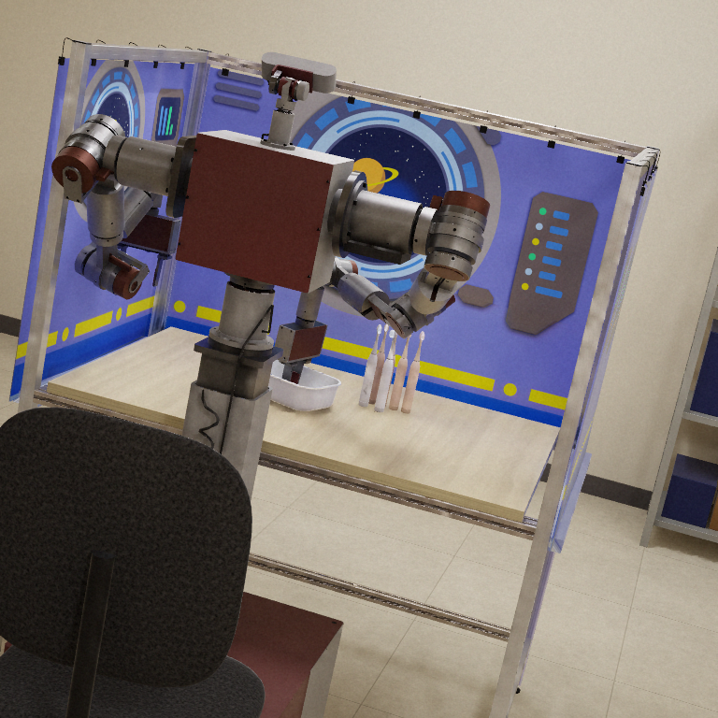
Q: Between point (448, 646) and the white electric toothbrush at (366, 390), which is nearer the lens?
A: The white electric toothbrush at (366, 390).
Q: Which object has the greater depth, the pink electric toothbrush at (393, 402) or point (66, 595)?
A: The pink electric toothbrush at (393, 402).
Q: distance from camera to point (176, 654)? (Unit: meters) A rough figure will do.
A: Roughly 2.1 metres.
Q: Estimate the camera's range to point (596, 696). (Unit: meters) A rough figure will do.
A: Roughly 3.9 metres.
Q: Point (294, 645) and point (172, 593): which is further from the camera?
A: Point (294, 645).
